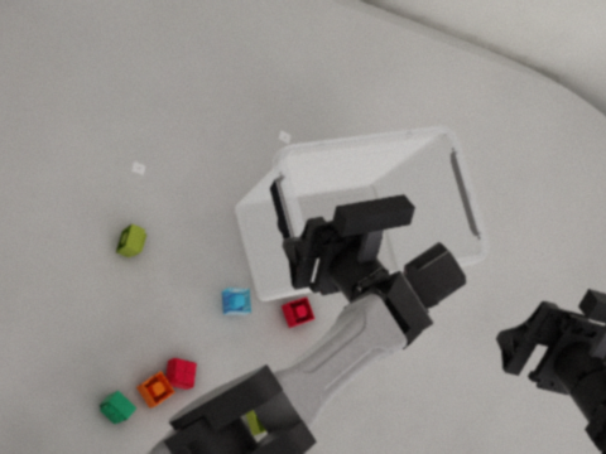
[request] What's the depth to the spot at pixel (320, 47), in centimeters?
[reply] I'd say 206 centimeters.
[request] Say the depth of the red toy brick located at (179, 378). Measure in centimeters.
[reply] Estimated at 178 centimeters.
[request] How far is the clear blue toy brick located at (234, 302) located from the spot at pixel (570, 13), in centimeters?
[reply] approx 71 centimeters
[request] What's the z-distance of the clear blue toy brick located at (234, 302) from the camera, in centimeters?
[reply] Maybe 185 centimeters.
[request] From the camera's point of view, is the lime green toy brick located at (133, 244) more than 80 centimeters away?
[reply] Yep
[request] Not the pixel distance, the real one: how far is the red toy brick located at (179, 378) from the orange toy brick located at (152, 385), in centimeters?
[reply] Somewhere around 4 centimeters.
[request] Can you tell me whether the spot at pixel (570, 13) or the orange toy brick located at (152, 385) is closer to the camera?
[reply] Going with the orange toy brick located at (152, 385).
[request] depth of the spot at pixel (73, 401)
Measure in centimeters.
[reply] About 173 centimeters.
